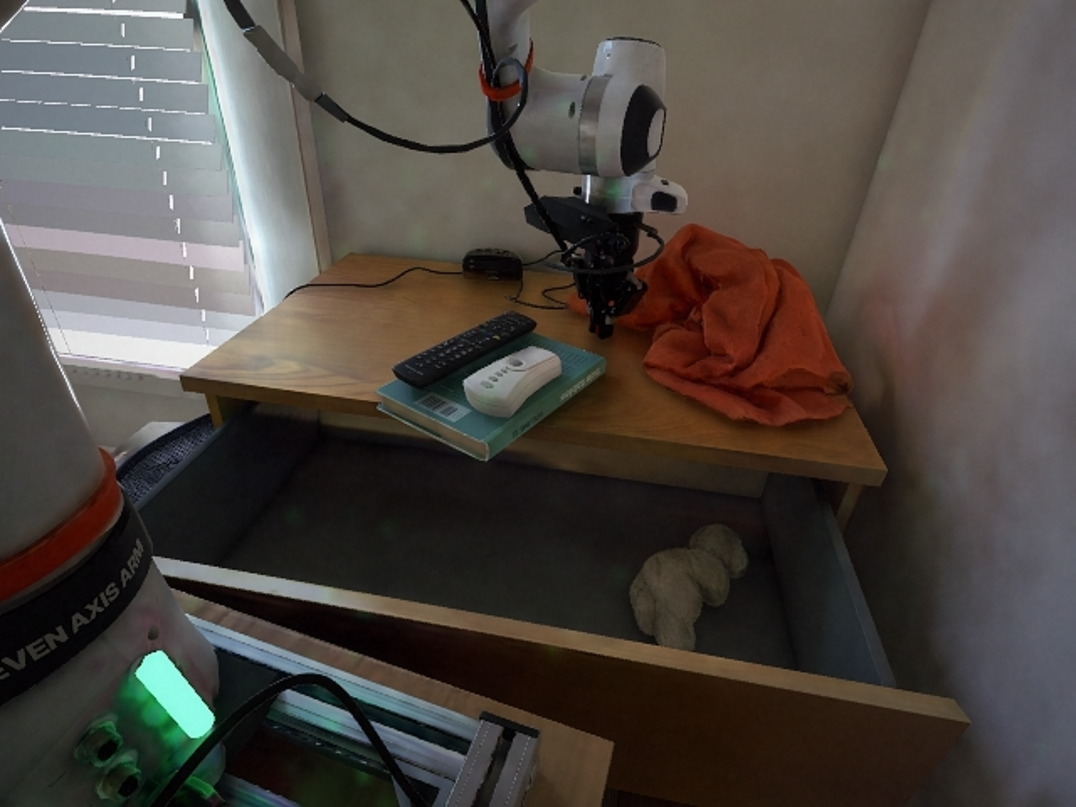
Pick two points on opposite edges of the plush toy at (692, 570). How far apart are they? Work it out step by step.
Real size ≈ 17.1 cm
Edges: (648, 635), (724, 525)
Size in the image = sqrt((724 - 648)^2 + (635 - 525)^2) = 134 px
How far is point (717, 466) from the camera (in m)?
0.900
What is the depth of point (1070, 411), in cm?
46.4
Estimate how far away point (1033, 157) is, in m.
0.550
